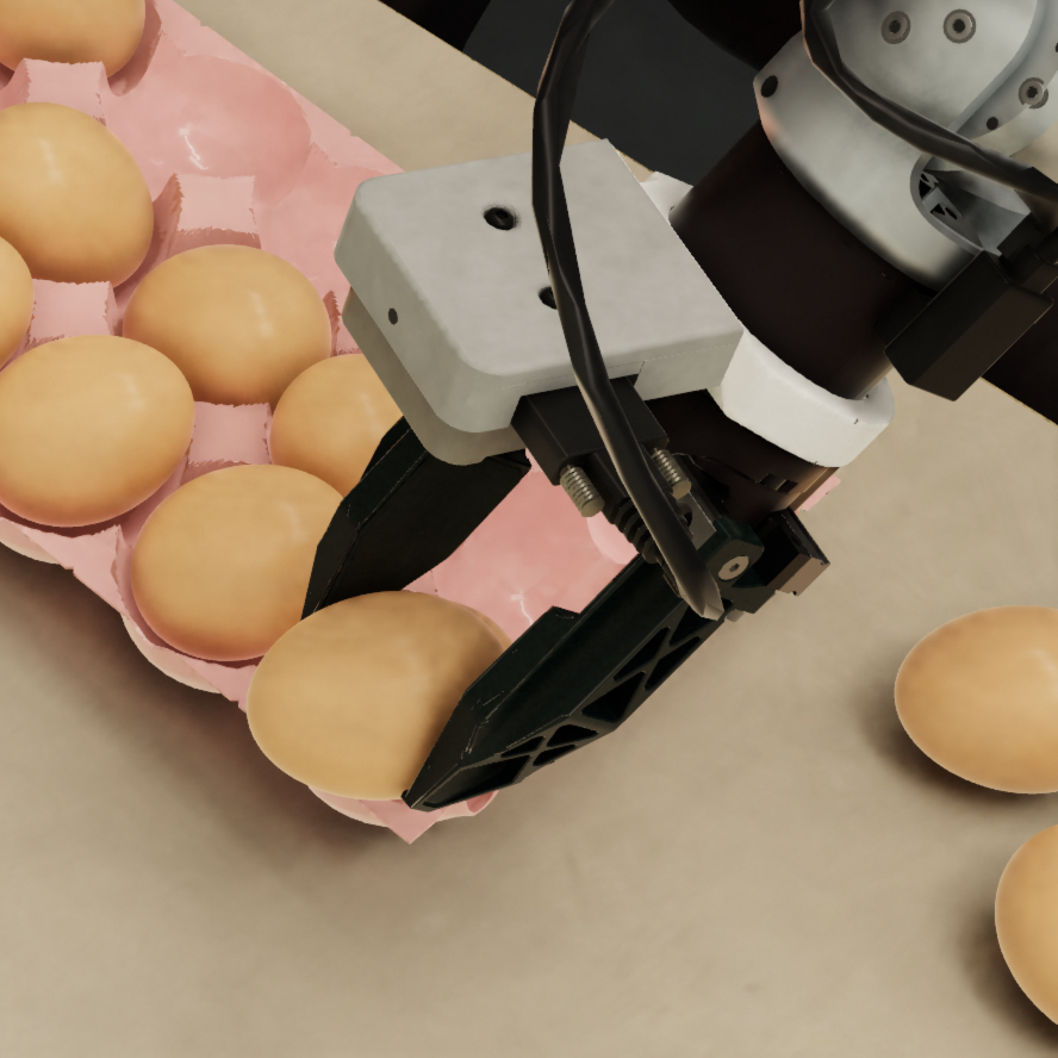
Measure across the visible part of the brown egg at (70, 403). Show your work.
Actual span ≈ 3.9 cm
Edges: (41, 344), (125, 512)
Span in pixels = √((125 − 41)² + (512 − 344)²) = 188 px
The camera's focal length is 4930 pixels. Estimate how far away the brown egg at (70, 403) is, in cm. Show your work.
Distance from the camera = focal length × actual span / span in pixels = 4930 × 3.9 / 188 = 102.3 cm
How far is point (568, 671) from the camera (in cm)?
89.9
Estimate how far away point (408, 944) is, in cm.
100.1
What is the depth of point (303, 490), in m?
1.006
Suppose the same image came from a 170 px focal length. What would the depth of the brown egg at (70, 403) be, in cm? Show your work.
Distance from the camera = focal length × actual span / span in pixels = 170 × 3.9 / 188 = 3.5 cm
